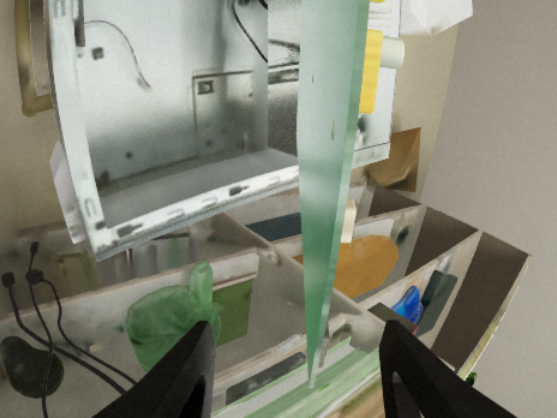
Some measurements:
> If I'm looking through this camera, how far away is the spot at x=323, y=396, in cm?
37.5 cm, roughly.
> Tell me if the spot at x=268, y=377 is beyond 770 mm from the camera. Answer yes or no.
no
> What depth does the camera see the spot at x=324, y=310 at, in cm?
7.4 cm from the camera.
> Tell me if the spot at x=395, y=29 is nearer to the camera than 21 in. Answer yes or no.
yes
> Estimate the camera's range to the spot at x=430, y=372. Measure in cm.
Maybe 5.7 cm.
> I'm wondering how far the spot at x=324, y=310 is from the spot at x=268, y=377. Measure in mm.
~398 mm
